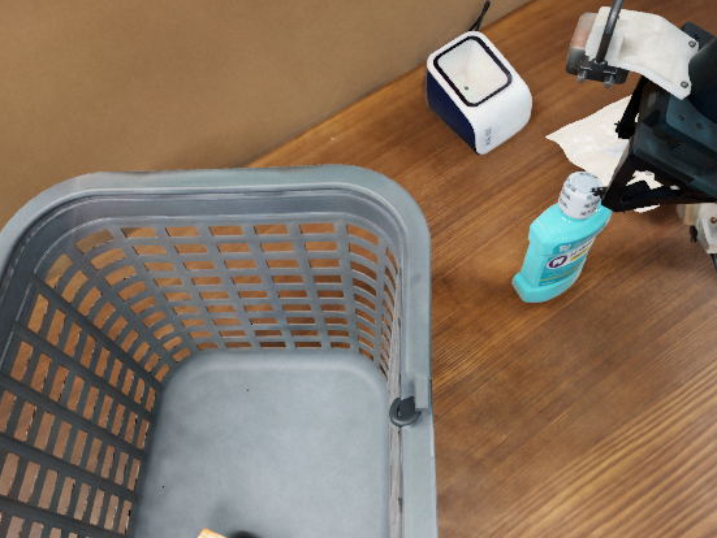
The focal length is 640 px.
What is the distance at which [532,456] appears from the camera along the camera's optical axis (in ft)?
1.983

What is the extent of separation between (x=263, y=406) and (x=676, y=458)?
38.2cm

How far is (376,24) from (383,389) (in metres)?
0.443

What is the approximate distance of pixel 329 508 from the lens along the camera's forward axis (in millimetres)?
572

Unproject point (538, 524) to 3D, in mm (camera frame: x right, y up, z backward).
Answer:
(157, -224, -575)

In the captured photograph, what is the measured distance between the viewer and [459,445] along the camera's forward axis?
24.23 inches

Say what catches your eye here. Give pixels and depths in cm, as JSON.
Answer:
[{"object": "teal bottle", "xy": [574, 237], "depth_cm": 57.0}, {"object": "white barcode scanner", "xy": [491, 89], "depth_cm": 78.0}, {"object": "grey plastic basket", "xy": [223, 433], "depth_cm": 61.4}]

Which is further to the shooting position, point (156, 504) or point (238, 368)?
point (238, 368)

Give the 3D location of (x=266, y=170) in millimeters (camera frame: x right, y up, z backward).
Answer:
(-65, 69, -445)

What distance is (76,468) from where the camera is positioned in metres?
0.490

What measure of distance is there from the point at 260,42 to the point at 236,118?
4.10 inches

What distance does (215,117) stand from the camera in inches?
28.75

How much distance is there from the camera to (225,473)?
1.951ft

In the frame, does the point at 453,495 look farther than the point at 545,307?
No

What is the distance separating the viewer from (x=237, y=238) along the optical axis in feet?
1.588

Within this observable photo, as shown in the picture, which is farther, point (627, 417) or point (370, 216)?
point (627, 417)

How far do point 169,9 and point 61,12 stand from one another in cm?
10.0

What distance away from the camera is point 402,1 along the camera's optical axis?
30.29 inches
